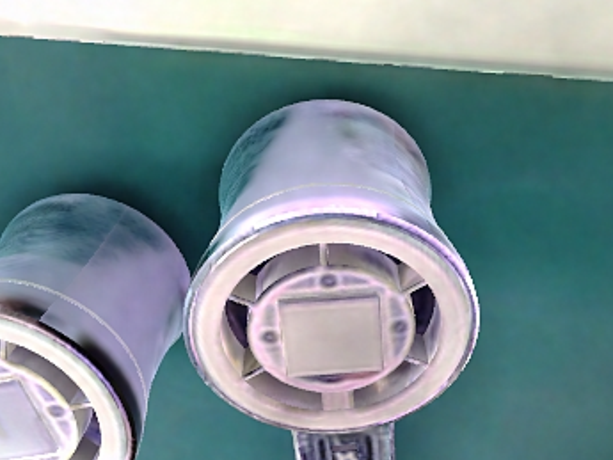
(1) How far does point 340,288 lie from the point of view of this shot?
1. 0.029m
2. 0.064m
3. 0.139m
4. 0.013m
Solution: 3. 0.139m
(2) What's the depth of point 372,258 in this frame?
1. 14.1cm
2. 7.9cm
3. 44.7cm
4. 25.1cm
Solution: 1. 14.1cm
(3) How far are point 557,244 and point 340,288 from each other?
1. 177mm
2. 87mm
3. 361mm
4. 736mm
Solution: 2. 87mm
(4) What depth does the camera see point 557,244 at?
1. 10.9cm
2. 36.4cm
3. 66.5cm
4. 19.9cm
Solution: 4. 19.9cm
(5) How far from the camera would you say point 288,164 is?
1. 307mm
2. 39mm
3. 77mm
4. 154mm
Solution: 4. 154mm
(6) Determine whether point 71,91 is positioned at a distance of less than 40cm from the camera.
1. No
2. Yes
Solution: 2. Yes
